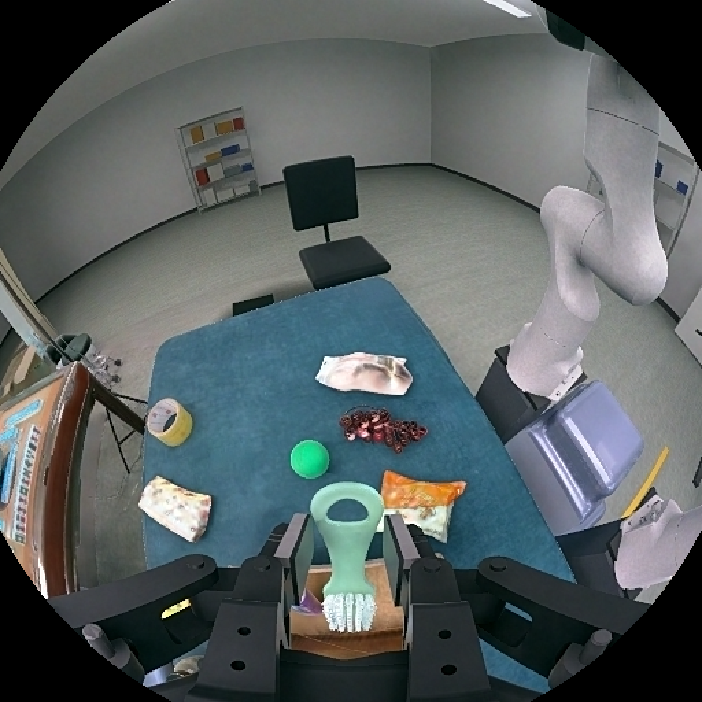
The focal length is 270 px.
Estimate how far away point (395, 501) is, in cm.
37.0
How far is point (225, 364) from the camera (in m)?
0.60
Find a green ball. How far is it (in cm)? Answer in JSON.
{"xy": [313, 457], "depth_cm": 38.8}
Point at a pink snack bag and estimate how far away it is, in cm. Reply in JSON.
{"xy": [362, 379], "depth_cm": 50.9}
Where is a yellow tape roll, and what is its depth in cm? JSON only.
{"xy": [177, 429], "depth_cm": 44.9}
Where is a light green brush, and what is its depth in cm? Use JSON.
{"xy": [353, 586], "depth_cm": 11.8}
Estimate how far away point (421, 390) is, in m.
0.52
